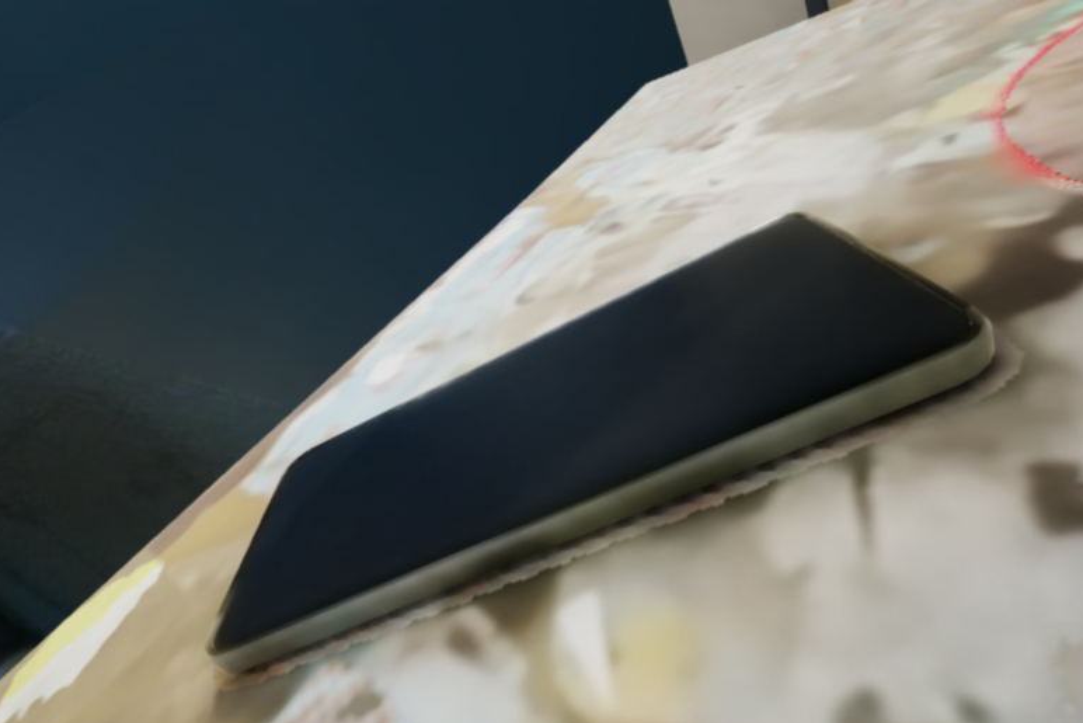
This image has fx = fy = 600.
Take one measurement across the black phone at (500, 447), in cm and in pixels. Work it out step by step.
Real span: about 16.7 cm
Opposite edges: (248, 548), (925, 278)
Span in pixels = sqrt((925 - 248)^2 + (548 - 278)^2) = 729 px
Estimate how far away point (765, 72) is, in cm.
28.4
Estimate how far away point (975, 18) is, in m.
0.207
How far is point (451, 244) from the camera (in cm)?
103.7
